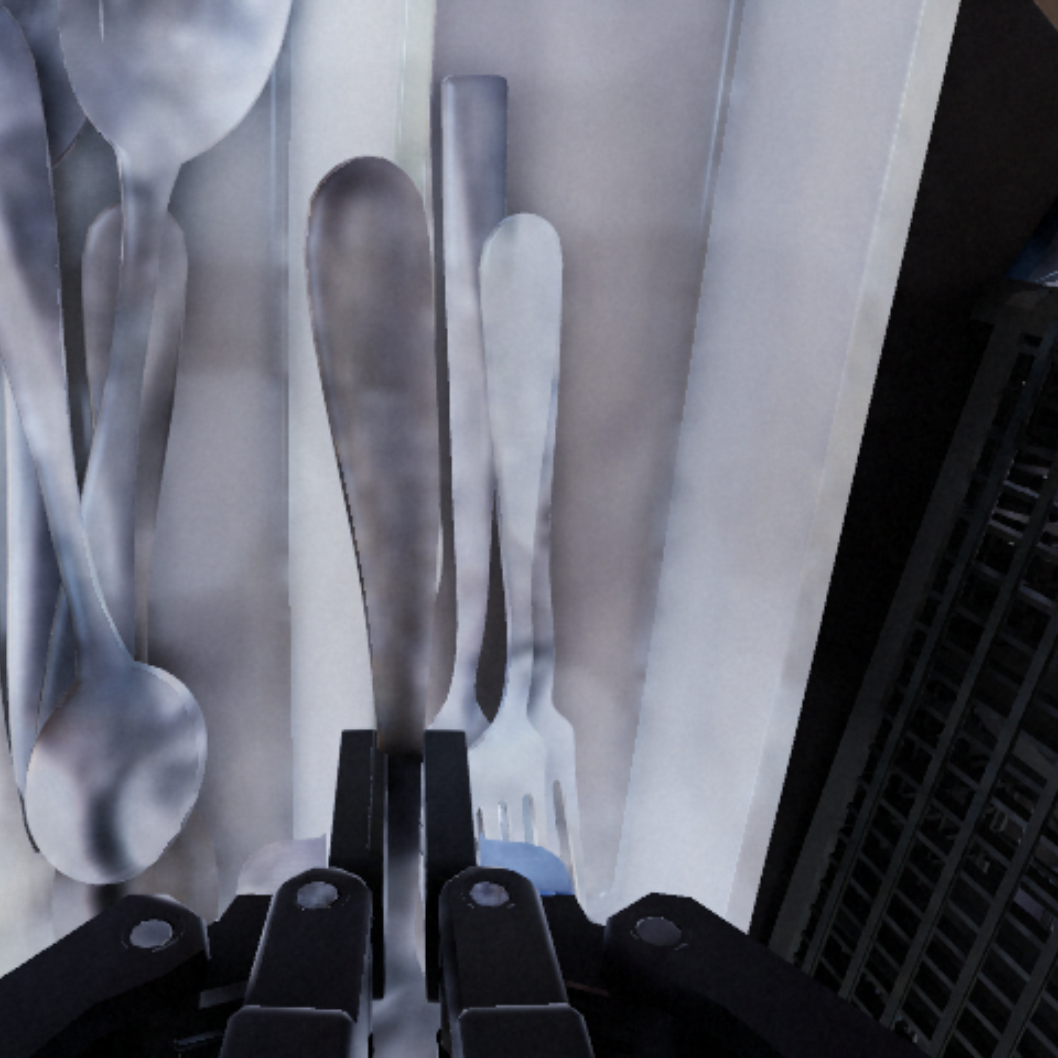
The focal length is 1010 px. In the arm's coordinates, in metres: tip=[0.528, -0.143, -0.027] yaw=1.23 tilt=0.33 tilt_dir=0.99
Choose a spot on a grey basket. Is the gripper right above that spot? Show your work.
Grey basket: pixel (957, 986)
Where the gripper would land: (329, 645)
Gap right in the picture ≈ 0.144 m
Gap up in the picture ≈ -0.098 m
Picture right, in the arm's axes = (cos(yaw), sin(yaw)) = (cos(1.23), sin(1.23)) = (0.334, 0.942)
Picture up, in the arm's axes = (-sin(yaw), cos(yaw)) = (-0.942, 0.334)
Move = gap right · picture right + gap up · picture up = 0.144 · (0.334, 0.942) + (-0.098) · (-0.942, 0.334) = (0.140, 0.103) m
New position = tip + move = (0.528, -0.143) + (0.140, 0.103) = (0.668, -0.040) m
Distance to move = √(0.140² + 0.103²) = 0.174 m
Lined up (within 0.02 m)? 0.174 ≥ 0.02, so no
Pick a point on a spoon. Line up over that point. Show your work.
Spoon: pixel (203, 51)
Where the gripper would land: (329, 645)
Gap right in the picture ≈ -0.013 m
Gap up in the picture ≈ 0.110 m
Picture right, in the arm's axes = (cos(yaw), sin(yaw)) = (cos(1.23), sin(1.23)) = (0.334, 0.942)
Picture up, in the arm's axes = (-sin(yaw), cos(yaw)) = (-0.942, 0.334)
Move = gap right · picture right + gap up · picture up = -0.013 · (0.334, 0.942) + 0.110 · (-0.942, 0.334) = (-0.108, 0.024) m
New position = tip + move = (0.528, -0.143) + (-0.108, 0.024) = (0.420, -0.119) m
Distance to move = √((-0.108)² + 0.024²) = 0.111 m
Lined up to begin with (within 0.02 m)? 0.111 ≥ 0.02, so no
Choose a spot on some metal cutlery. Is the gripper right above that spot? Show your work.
Metal cutlery: pixel (474, 102)
Where the gripper would land: (329, 645)
Gap right in the picture ≈ 0.037 m
Gap up in the picture ≈ 0.101 m
Picture right, in the arm's axes = (cos(yaw), sin(yaw)) = (cos(1.23), sin(1.23)) = (0.334, 0.942)
Picture up, in the arm's axes = (-sin(yaw), cos(yaw)) = (-0.942, 0.334)
Move = gap right · picture right + gap up · picture up = 0.037 · (0.334, 0.942) + 0.101 · (-0.942, 0.334) = (-0.083, 0.069) m
New position = tip + move = (0.528, -0.143) + (-0.083, 0.069) = (0.445, -0.074) m
Distance to move = √((-0.083)² + 0.069²) = 0.108 m
Lined up (within 0.02 m)? 0.108 ≥ 0.02, so no
